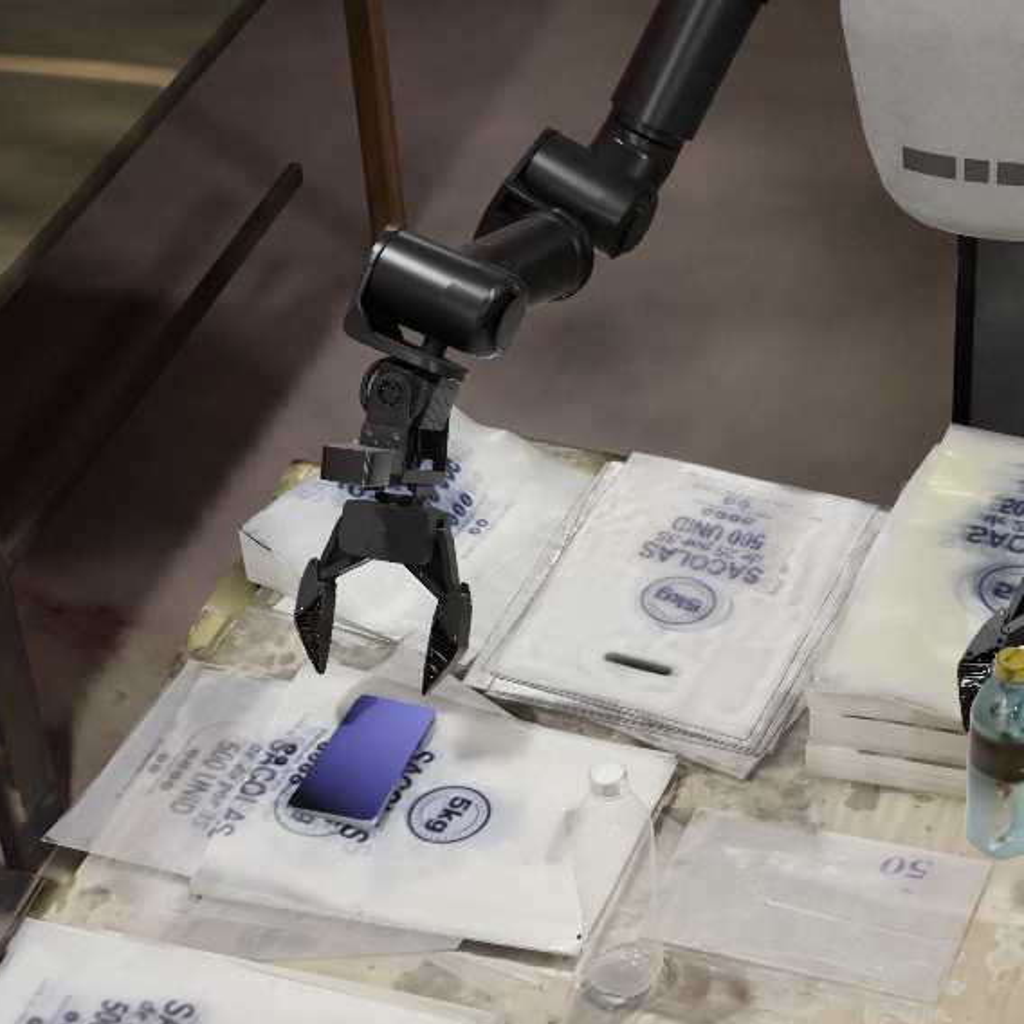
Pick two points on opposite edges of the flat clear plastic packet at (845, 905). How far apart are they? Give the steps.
True size ≈ 24.6 cm
Edges: (667, 866), (964, 932)
Size in pixels = √((964 − 667)² + (932 − 866)²) = 304 px
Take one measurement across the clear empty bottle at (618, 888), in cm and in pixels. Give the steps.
True size ≈ 6.1 cm
Edges: (577, 892), (657, 885)
Size in pixels = √((657 − 577)² + (892 − 885)²) = 80 px
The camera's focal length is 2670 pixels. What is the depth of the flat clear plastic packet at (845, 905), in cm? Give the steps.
Distance from the camera = focal length × true size / size in pixels = 2670 × 24.6 / 304 = 216.1 cm
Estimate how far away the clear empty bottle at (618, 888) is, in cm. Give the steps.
Distance from the camera = focal length × true size / size in pixels = 2670 × 6.1 / 80 = 203.6 cm
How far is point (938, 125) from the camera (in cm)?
232.8
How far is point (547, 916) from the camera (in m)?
2.11
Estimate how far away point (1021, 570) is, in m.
2.27
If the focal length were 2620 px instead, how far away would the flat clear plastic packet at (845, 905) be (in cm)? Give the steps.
Distance from the camera = focal length × true size / size in pixels = 2620 × 24.6 / 304 = 212.0 cm
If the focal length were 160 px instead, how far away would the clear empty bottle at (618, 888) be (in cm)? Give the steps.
Distance from the camera = focal length × true size / size in pixels = 160 × 6.1 / 80 = 12.2 cm
